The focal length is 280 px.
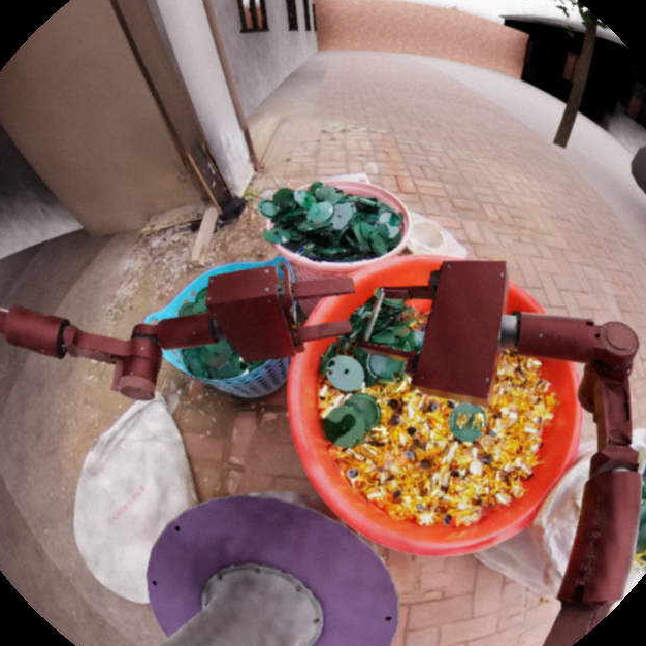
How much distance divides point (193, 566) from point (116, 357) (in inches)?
18.69

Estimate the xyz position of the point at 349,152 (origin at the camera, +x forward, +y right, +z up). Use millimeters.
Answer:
(1805, 193, 1255)

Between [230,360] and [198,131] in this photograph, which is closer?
[230,360]

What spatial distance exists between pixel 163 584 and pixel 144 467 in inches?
16.91

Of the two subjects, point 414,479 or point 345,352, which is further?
point 345,352

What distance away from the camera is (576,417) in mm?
371

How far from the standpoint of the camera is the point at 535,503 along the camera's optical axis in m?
0.315

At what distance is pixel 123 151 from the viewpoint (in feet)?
3.037

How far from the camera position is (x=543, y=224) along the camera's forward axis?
4.413 ft

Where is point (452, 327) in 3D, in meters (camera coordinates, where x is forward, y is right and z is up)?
(0.282, 0.140, -0.005)

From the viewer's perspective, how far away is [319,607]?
34.6cm

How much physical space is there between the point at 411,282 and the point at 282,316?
0.409 metres

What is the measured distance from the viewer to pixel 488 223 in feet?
4.381

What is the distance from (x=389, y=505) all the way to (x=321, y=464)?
147 millimetres

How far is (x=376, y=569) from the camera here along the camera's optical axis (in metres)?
0.393

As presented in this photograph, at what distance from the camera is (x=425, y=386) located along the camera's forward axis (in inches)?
10.69

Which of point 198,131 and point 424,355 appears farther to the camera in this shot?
point 198,131
